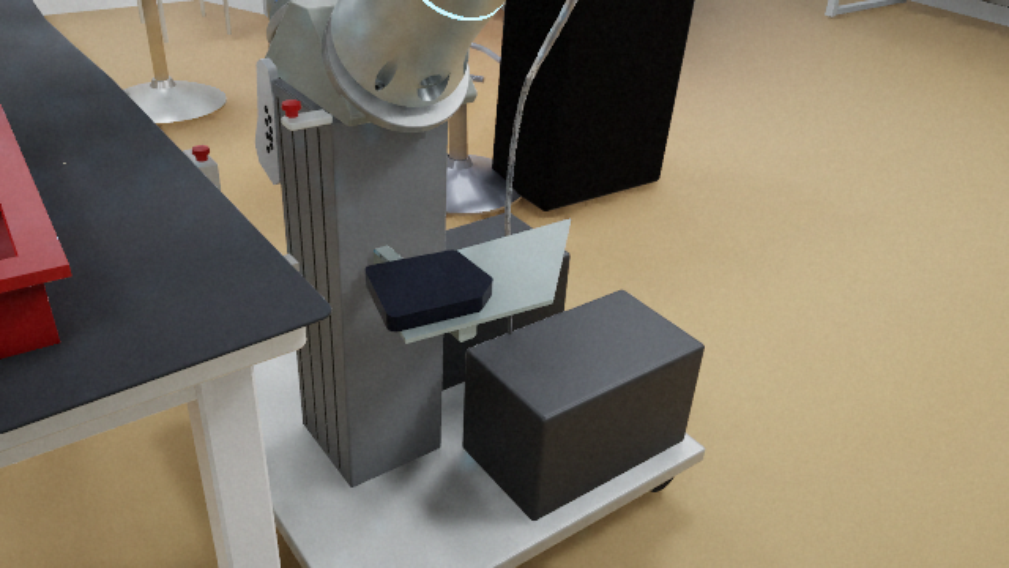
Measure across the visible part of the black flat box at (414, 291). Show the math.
Physical size ~ 14.1 cm
Endpoints: (373, 300), (491, 276)
Size in the image = sqrt((491 - 373)**2 + (300 - 276)**2) = 120 px
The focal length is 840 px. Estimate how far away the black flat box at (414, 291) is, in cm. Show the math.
Depth = focal length * physical size / size in the image = 840 * 14.1 / 120 = 98.7 cm
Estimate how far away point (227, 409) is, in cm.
57.4
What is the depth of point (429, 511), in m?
1.228
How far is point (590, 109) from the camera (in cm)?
216.3
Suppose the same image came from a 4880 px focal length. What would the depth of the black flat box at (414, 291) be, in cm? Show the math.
Depth = focal length * physical size / size in the image = 4880 * 14.1 / 120 = 573.4 cm
